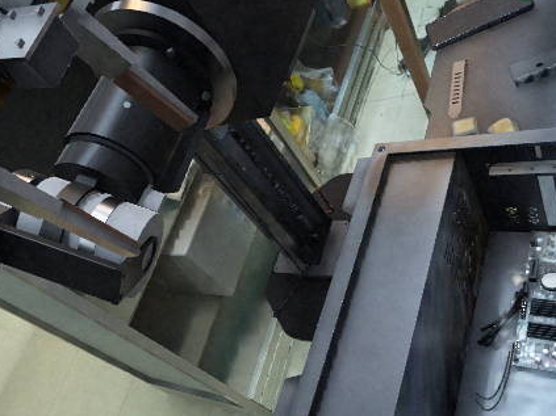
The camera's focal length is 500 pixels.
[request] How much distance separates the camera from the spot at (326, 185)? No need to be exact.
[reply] approx. 153 cm
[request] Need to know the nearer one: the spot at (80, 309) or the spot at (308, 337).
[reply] the spot at (80, 309)
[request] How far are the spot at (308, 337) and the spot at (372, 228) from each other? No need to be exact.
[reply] approx. 76 cm
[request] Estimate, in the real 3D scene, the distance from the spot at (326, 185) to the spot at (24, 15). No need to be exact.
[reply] approx. 136 cm
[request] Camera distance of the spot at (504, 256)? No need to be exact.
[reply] approx. 66 cm
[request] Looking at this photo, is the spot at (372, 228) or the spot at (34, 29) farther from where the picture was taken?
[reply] the spot at (372, 228)
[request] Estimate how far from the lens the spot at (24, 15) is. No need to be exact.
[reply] approx. 19 cm
